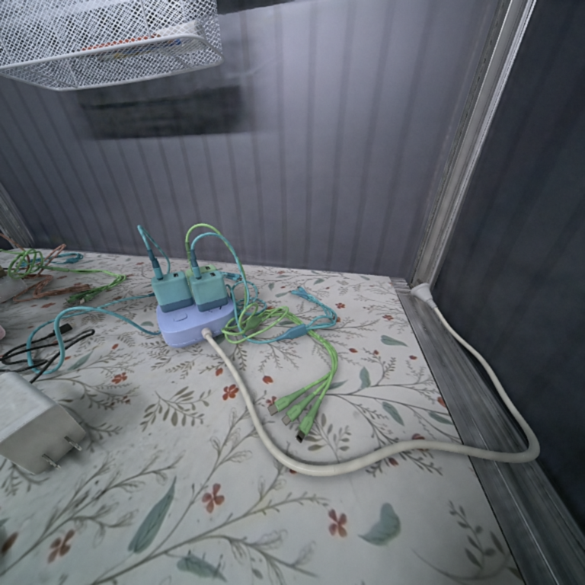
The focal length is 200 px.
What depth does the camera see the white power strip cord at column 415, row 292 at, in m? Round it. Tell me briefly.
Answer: About 0.38m from the camera.
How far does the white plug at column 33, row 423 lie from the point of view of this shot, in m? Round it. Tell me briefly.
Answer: 0.14m from the camera.
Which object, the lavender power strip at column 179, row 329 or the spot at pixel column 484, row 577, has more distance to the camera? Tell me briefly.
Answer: The lavender power strip at column 179, row 329, I'd say.
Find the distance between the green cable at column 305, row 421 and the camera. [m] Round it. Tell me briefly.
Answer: Looks like 0.17m.
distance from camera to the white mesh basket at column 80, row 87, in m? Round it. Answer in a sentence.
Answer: It's about 0.40m away.
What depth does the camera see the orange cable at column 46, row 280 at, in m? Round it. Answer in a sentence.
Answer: It's roughly 0.43m from the lens.
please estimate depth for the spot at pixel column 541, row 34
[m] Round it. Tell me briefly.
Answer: Around 0.23m.
